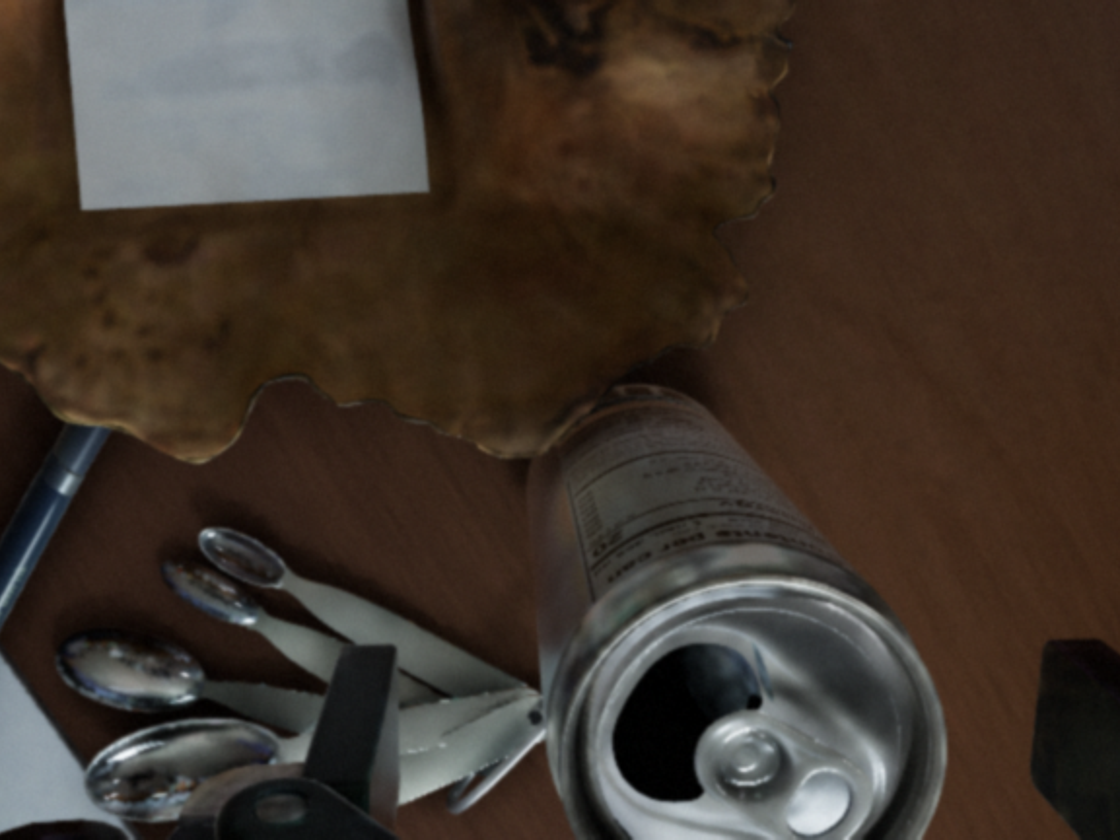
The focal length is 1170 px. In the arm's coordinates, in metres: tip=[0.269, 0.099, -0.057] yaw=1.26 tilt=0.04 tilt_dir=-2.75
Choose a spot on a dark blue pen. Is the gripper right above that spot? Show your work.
Dark blue pen: pixel (76, 444)
Where the gripper would land: (688, 644)
Error right in the picture ≈ -0.138 m
Error up in the picture ≈ 0.003 m
Picture right, in the arm's axes = (cos(yaw), sin(yaw)) = (cos(1.26), sin(1.26)) = (0.306, 0.952)
Picture up, in the arm's axes = (-sin(yaw), cos(yaw)) = (-0.952, 0.306)
Move = error right × picture right + error up × picture up = -0.138 × (0.306, 0.952) + 0.003 × (-0.952, 0.306) = (-0.045, -0.130) m
Target = tip + move = (0.269, 0.099) + (-0.045, -0.130) = (0.224, -0.031) m
Length of the move = √((-0.045)² + (-0.130)²) = 0.138 m
Lined up (within 0.02 m)? 0.138 ≥ 0.02, so no
